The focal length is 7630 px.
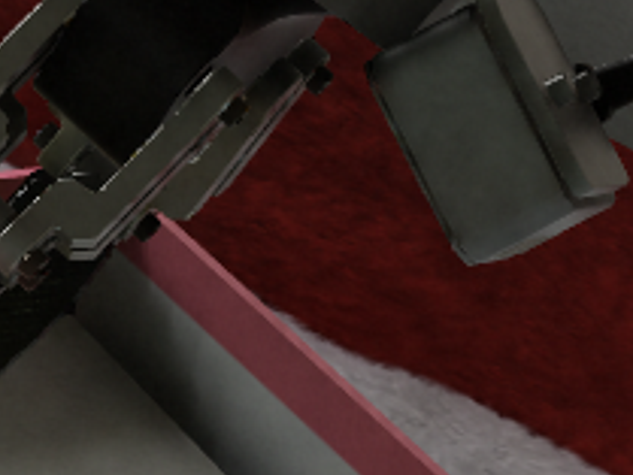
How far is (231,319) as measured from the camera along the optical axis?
1.53 meters

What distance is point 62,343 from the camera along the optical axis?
5.116ft

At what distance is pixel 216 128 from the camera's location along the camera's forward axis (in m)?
1.36

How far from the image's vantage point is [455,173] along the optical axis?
4.450ft

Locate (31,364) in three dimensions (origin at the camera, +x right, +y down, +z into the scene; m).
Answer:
(-0.058, 0.026, 1.550)

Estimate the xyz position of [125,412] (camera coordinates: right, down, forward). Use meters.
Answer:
(-0.039, 0.036, 1.542)

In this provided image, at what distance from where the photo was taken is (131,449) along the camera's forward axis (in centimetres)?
153.1

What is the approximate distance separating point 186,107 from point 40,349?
21.8cm

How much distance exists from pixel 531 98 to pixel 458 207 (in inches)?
0.92

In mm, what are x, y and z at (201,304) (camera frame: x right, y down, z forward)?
(-23, 13, 1536)

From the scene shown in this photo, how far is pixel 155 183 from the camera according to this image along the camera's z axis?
1.35 metres

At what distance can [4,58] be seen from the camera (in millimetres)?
1344

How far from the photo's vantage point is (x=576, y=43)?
2396 mm

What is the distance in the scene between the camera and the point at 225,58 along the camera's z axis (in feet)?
4.45

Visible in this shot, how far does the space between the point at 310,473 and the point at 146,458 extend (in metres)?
0.04
